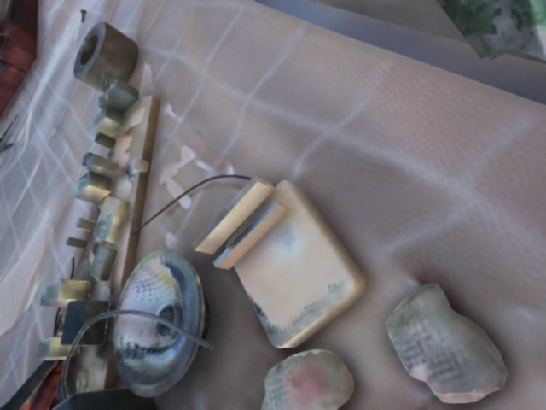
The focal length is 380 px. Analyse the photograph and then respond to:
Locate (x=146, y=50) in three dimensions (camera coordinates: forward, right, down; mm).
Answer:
(247, -83, -101)

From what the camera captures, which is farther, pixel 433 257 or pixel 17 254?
pixel 17 254

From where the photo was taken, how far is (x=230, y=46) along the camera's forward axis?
0.18 meters

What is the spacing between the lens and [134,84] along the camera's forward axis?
0.24 m

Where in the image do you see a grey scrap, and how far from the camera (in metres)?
(426, 325), 0.085 metres

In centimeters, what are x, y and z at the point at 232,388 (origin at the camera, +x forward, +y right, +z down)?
(12.8, -1.4, 6.2)

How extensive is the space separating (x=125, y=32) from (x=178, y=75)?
0.10 metres

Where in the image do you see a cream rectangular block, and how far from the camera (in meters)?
(291, 262), 0.115 meters

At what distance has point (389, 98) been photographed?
4.70 inches

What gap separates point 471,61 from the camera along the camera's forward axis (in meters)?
0.60

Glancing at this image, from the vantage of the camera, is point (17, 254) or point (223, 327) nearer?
point (223, 327)

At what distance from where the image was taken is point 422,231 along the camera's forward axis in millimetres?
101

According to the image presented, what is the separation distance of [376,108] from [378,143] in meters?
0.01

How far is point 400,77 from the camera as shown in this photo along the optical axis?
0.12 m

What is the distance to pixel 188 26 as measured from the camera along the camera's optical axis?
0.719ft

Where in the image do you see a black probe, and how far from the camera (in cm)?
[40, 376], 19.1 cm

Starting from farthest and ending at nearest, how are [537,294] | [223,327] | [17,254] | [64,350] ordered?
[17,254] → [64,350] → [223,327] → [537,294]

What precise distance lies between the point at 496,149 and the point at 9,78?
0.52 meters

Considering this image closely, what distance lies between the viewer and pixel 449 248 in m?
0.10

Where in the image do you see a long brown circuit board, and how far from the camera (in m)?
(101, 185), 0.207 m

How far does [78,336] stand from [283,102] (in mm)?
127
